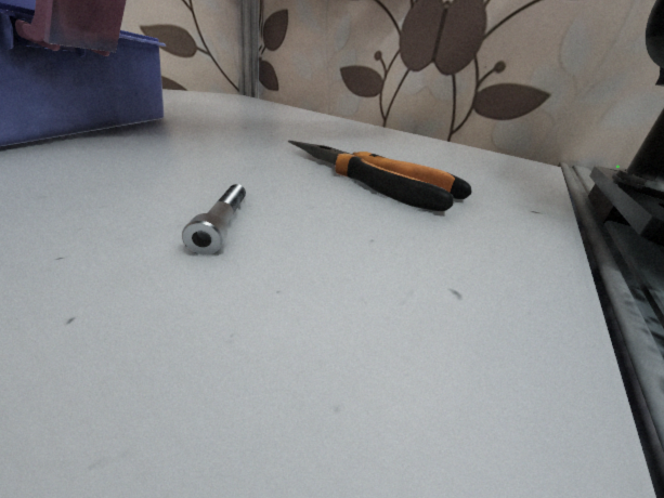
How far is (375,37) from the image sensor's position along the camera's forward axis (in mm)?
534

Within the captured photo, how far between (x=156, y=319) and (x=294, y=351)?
3.8 cm

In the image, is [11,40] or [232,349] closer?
[232,349]

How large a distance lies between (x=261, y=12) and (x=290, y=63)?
0.14m

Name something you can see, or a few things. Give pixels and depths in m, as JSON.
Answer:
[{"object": "silver bolt", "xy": [203, 226], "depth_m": 0.102}]

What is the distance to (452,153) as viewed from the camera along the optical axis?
1.188 feet

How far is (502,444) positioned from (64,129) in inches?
11.67

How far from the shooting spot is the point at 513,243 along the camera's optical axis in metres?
0.15

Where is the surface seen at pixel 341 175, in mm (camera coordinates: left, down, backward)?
(-9, -57, -215)

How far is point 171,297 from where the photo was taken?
89mm

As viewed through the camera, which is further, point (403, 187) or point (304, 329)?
point (403, 187)

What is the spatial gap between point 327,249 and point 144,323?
66 millimetres

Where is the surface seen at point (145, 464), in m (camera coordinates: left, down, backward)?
(0.032, 0.037, -0.054)

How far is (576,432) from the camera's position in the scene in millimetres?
65

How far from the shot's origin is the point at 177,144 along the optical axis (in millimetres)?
236

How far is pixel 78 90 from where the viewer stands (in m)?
0.21

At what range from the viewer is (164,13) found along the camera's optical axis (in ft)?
1.80

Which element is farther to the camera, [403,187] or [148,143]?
[148,143]
